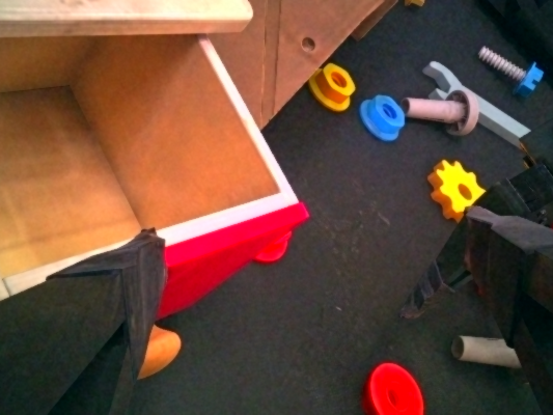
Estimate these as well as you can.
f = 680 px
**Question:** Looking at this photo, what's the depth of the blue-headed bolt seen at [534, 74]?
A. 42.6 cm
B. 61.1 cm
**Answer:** B. 61.1 cm

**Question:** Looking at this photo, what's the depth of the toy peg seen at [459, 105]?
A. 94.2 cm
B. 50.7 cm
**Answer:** B. 50.7 cm

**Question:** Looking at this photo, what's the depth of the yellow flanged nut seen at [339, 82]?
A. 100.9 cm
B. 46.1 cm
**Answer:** B. 46.1 cm

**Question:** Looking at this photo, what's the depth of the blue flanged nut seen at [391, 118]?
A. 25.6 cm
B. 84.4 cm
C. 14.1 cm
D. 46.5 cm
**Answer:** D. 46.5 cm

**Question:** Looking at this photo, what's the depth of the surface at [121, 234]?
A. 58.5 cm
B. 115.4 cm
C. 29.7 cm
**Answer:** C. 29.7 cm

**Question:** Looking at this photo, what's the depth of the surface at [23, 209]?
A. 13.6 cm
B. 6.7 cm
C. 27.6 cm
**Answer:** C. 27.6 cm

